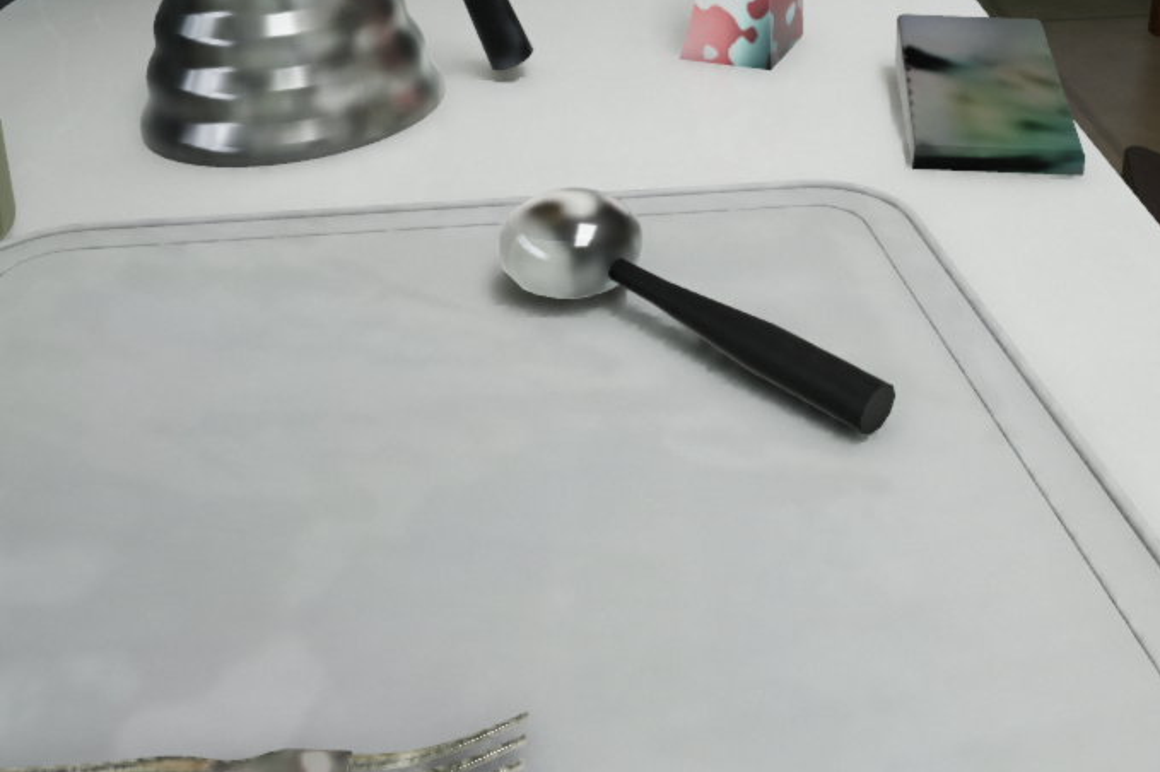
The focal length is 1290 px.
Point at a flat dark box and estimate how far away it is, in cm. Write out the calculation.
Position in the image: (962, 76)
Edges: (900, 91), (1065, 97)
Size in the image = sqrt((1065 - 900)^2 + (97 - 91)^2) = 165 px
Actual size: about 7.6 cm
Depth = focal length * actual size / size in the image = 1290 * 7.6 / 165 = 59.4 cm
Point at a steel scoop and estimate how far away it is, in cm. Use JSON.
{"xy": [557, 258], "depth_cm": 46.2}
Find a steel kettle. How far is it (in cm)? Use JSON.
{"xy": [248, 82], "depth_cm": 61.4}
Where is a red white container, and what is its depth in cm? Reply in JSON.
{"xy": [766, 2], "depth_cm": 68.8}
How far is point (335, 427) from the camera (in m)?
0.419
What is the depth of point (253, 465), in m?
0.403
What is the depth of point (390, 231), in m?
0.545
